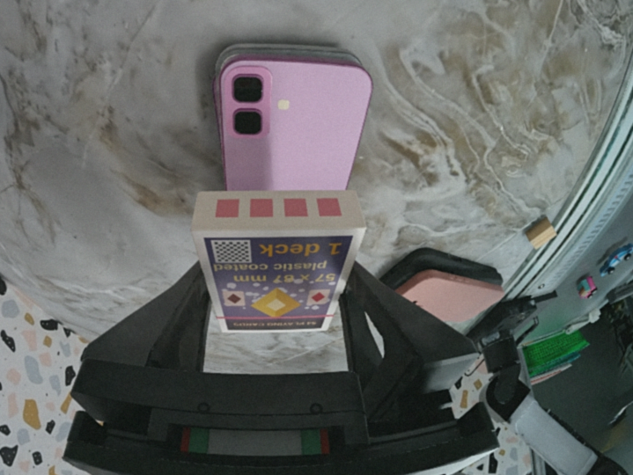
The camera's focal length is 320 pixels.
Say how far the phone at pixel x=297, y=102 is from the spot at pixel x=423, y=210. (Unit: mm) 150 mm
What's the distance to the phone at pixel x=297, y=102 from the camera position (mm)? 136 mm
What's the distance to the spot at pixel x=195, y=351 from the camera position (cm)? 11.7 cm
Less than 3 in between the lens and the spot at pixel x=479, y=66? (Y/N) N
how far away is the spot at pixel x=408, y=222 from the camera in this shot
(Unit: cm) 25.4 cm
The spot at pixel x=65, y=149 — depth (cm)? 15.9 cm
